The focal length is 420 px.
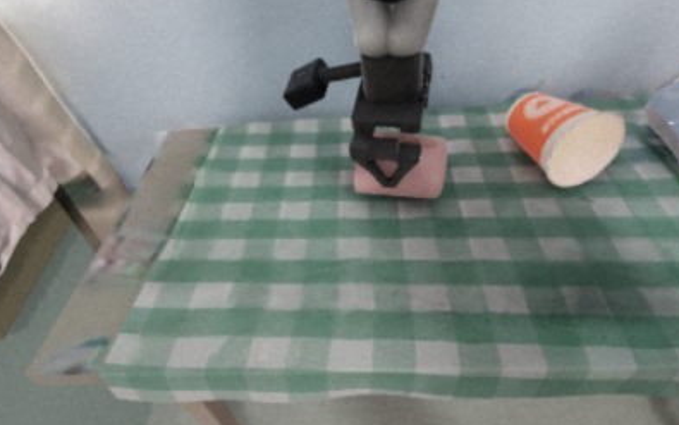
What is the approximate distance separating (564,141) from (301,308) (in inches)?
15.71

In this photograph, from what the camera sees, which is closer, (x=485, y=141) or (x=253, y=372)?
(x=253, y=372)

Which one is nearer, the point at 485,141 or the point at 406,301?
the point at 406,301

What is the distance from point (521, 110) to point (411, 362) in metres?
0.349

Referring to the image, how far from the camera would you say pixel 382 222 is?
0.487 m

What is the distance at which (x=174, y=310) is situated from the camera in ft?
1.357

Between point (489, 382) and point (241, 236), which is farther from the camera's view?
point (241, 236)

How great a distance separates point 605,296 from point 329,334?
0.863ft

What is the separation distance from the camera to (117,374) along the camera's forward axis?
368mm

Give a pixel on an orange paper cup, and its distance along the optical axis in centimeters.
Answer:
(599, 138), 51.2 centimeters

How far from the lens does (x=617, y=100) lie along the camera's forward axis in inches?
24.90

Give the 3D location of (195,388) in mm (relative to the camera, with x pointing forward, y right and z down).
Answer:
(378, -136, 165)

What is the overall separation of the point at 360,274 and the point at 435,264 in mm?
80

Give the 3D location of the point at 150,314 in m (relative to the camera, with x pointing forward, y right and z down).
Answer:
(0.412, -0.194, 0.104)

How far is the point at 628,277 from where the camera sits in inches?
16.38

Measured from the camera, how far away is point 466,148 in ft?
1.886

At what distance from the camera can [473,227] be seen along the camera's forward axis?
0.472 metres

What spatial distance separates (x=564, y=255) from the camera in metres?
0.440
